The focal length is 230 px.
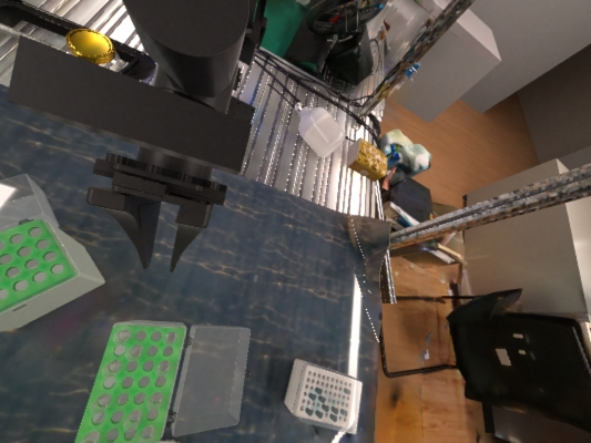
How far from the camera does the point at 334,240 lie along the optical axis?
622 mm

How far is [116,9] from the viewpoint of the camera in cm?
56.9

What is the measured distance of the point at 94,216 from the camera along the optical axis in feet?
1.362

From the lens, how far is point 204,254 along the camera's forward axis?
0.474 m

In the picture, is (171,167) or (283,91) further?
(283,91)

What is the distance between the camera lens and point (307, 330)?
1.688ft

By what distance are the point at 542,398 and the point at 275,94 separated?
1682mm

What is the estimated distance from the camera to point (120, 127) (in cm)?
9.8

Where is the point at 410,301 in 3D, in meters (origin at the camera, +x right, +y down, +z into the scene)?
(0.829, 0.578, 1.644)

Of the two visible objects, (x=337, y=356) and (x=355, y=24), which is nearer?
(x=337, y=356)

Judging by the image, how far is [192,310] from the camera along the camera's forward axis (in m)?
0.434

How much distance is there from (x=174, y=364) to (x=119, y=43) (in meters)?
0.699

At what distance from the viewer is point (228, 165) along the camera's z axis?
11.4 centimetres

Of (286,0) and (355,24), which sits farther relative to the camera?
(286,0)

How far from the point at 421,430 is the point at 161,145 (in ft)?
6.498

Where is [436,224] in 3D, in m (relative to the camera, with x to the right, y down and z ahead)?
(0.291, 0.006, 0.474)

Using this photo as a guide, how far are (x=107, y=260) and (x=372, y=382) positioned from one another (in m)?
0.621
